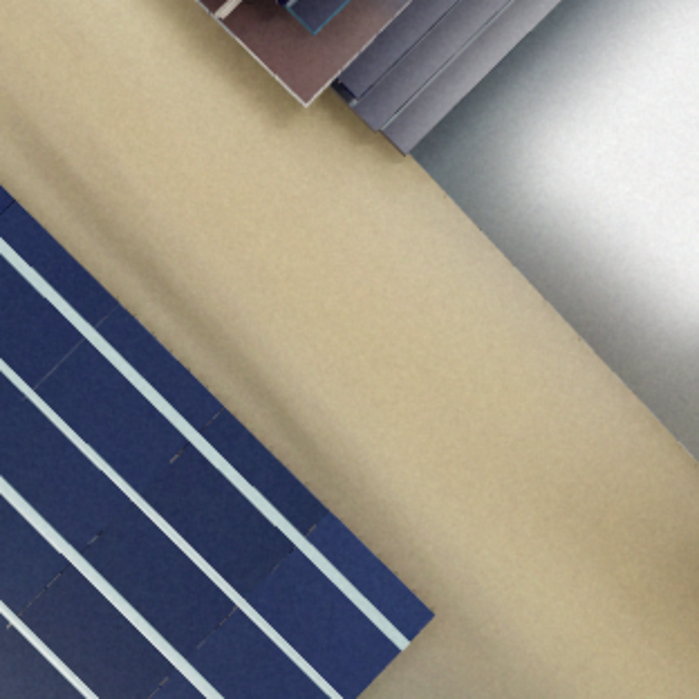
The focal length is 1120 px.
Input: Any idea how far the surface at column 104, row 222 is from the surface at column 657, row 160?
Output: 0.142 m
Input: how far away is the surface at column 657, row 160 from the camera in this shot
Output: Maybe 0.288 m.
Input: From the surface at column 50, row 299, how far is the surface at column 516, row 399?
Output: Best guess: 0.120 m.
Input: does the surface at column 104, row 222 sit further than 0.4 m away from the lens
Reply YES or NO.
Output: NO
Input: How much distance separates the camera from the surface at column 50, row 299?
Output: It's about 0.280 m away.
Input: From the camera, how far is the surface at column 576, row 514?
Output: That's 0.288 m.
